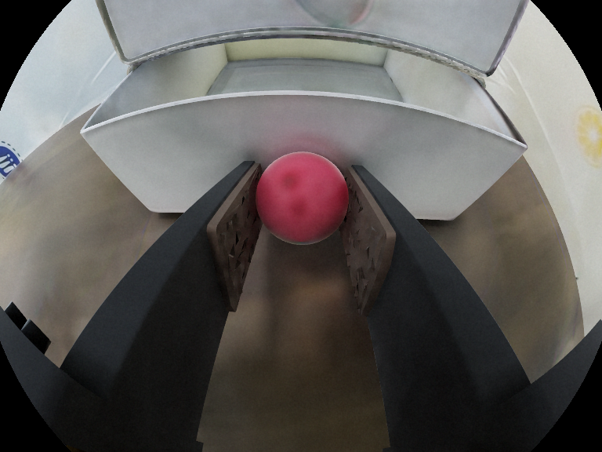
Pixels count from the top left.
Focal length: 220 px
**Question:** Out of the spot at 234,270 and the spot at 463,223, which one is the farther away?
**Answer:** The spot at 463,223

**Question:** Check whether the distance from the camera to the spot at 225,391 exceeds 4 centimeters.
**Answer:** Yes

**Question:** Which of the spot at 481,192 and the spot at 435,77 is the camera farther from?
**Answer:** The spot at 435,77

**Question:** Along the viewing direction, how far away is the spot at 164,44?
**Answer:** 6.1 centimeters

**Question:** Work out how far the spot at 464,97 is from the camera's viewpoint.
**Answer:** 8.5 centimeters

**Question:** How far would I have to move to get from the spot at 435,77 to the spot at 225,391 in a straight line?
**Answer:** 21.9 centimeters

